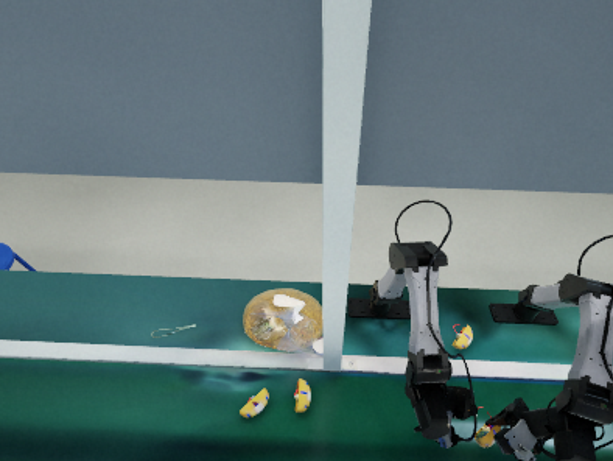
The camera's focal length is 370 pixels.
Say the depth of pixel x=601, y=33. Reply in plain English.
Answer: 45.6 centimeters, roughly.
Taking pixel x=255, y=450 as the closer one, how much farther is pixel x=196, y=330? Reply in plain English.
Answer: 24.0 centimeters more distance.
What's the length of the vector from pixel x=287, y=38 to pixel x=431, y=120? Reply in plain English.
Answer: Around 22.7 centimeters, point to point.
